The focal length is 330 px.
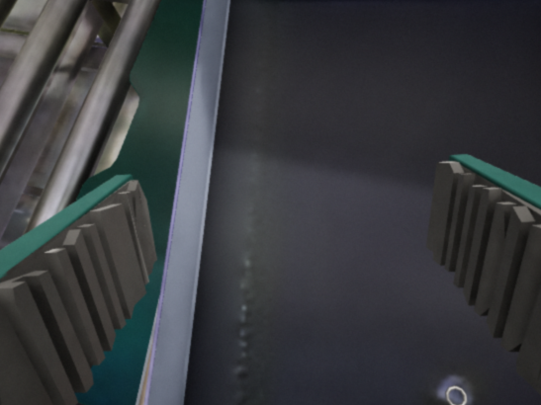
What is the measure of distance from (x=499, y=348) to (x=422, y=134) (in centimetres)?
12.0

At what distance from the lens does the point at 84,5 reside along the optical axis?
44.4 cm

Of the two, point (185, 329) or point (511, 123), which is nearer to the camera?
point (185, 329)

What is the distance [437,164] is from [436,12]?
20.8 cm

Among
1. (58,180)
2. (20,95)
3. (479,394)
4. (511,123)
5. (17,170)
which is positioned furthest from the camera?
(17,170)

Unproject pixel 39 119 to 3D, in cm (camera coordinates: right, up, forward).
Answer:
(-34.2, 12.3, 47.3)

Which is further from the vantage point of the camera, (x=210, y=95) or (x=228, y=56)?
(x=228, y=56)

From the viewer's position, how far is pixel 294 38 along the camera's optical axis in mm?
225

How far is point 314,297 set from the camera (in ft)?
0.581

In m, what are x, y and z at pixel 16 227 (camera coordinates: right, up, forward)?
(-0.889, -0.088, 1.128)

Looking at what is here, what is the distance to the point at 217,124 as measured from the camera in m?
0.210

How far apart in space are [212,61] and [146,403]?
18.3 centimetres

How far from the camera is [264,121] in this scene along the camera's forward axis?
0.209 meters

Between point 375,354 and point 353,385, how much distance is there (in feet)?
0.061

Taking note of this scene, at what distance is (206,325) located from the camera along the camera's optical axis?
177mm

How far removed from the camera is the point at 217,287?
0.596ft

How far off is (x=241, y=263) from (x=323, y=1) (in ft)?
0.636

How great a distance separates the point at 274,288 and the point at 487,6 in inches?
9.35

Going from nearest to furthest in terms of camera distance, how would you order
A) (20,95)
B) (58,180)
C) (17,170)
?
1. (58,180)
2. (20,95)
3. (17,170)

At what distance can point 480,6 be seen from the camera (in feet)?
0.731

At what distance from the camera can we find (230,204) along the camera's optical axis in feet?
0.638

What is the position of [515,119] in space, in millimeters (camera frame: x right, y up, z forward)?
(148, 51, 198)

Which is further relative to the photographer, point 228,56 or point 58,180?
point 58,180
